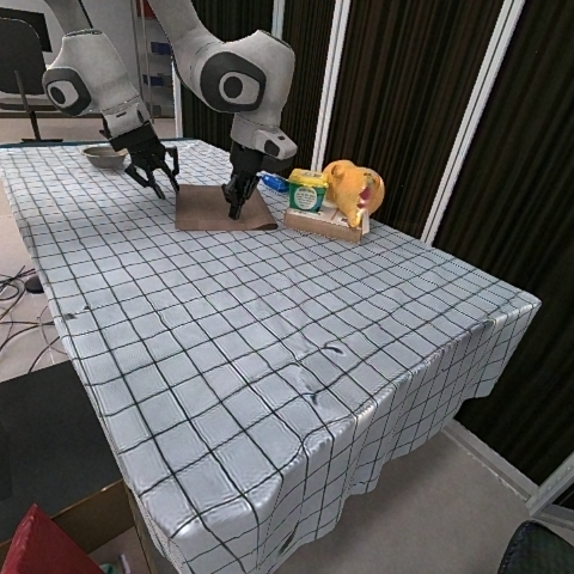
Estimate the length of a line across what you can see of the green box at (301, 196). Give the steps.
True span ≈ 7.5 cm
Edges: (289, 195), (322, 200)
Span in the image = √((322 - 289)² + (200 - 195)²) = 33 px
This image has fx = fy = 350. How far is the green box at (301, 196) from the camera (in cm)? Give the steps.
Distance = focal length × true span / span in the image = 350 × 7.5 / 33 = 79.5 cm
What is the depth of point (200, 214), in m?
0.798
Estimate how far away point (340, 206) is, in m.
0.758
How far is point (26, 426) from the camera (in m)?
0.947
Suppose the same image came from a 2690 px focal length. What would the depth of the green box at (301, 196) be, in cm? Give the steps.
Distance = focal length × true span / span in the image = 2690 × 7.5 / 33 = 611.4 cm
